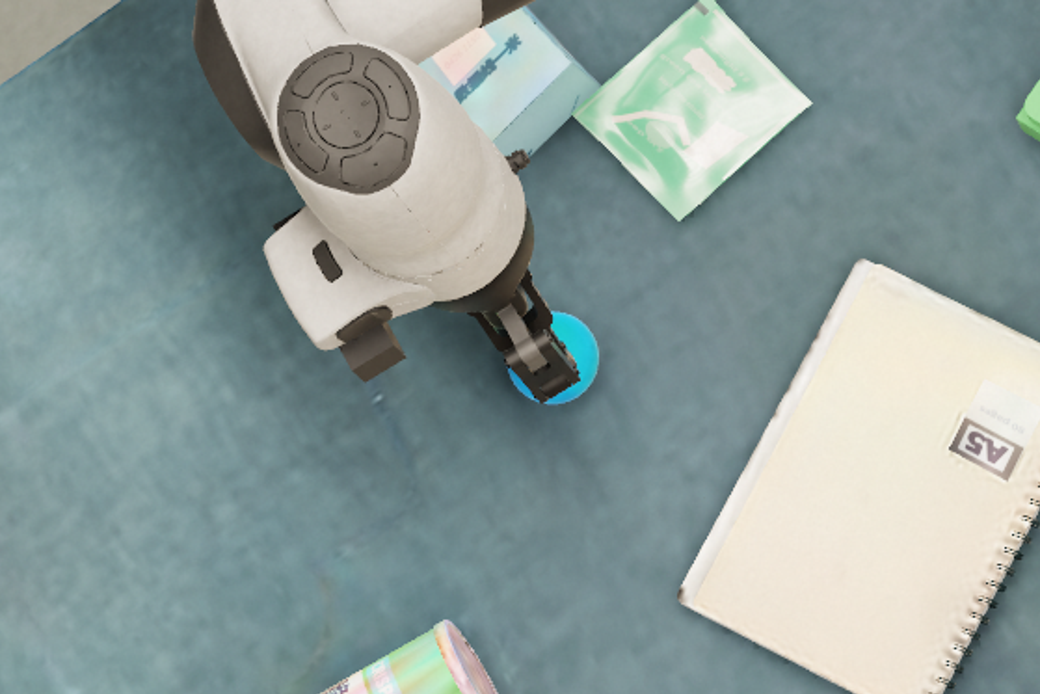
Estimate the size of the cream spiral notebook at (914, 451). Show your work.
True span: about 21.3 cm
Endpoints: (802, 665), (986, 316)
Span in the image = sqrt((986 - 802)^2 + (665 - 316)^2) = 395 px
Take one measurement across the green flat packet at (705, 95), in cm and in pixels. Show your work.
True span: about 9.8 cm
Endpoints: (625, 167), (758, 48)
Span in the image = sqrt((758 - 625)^2 + (167 - 48)^2) = 178 px
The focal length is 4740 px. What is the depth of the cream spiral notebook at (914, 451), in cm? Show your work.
Distance = focal length * true span / span in the image = 4740 * 21.3 / 395 = 255.6 cm
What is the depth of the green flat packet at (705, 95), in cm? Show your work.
Distance = focal length * true span / span in the image = 4740 * 9.8 / 178 = 261.0 cm
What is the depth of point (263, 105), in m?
2.289
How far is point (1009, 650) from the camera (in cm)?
252.6
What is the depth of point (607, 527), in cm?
260.7
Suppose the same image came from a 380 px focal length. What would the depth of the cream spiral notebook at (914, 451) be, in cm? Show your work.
Distance = focal length * true span / span in the image = 380 * 21.3 / 395 = 20.5 cm
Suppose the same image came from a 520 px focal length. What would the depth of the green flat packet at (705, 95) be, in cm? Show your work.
Distance = focal length * true span / span in the image = 520 * 9.8 / 178 = 28.6 cm
